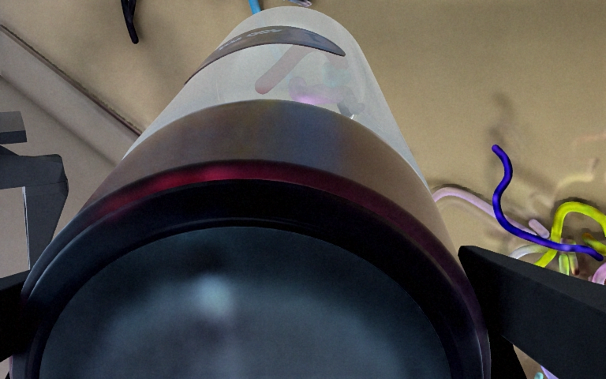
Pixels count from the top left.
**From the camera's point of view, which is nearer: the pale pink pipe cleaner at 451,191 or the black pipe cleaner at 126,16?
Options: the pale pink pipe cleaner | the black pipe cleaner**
the pale pink pipe cleaner

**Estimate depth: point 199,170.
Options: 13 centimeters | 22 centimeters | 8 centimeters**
8 centimeters

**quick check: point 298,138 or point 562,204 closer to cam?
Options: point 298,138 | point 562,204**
point 298,138

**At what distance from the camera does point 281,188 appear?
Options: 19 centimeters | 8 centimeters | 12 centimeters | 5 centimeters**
8 centimeters

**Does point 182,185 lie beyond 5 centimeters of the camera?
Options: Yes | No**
Yes

